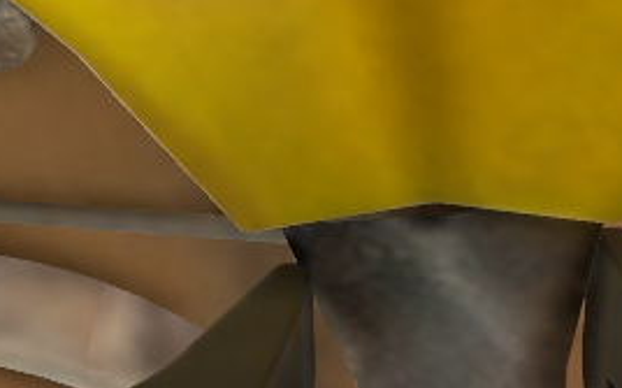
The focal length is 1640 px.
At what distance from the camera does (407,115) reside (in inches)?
4.73

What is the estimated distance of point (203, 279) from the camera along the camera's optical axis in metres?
0.210

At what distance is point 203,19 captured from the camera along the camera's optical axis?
11.7 cm

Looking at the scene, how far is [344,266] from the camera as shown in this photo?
13.6 centimetres

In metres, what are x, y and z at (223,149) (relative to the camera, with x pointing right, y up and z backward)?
(-0.007, 0.003, -0.125)

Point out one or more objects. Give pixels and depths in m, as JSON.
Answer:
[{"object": "candle wick", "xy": [70, 212], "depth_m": 0.200}, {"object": "yellow scissors", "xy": [335, 26], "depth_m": 0.116}]

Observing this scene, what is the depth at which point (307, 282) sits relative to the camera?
0.437 ft

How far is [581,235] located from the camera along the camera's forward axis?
0.428 ft

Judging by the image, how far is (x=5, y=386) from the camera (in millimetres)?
229

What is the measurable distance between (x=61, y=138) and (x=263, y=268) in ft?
0.100

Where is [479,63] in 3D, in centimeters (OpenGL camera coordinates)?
(1.2, 0.9, -11.6)

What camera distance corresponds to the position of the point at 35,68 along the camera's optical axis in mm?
189
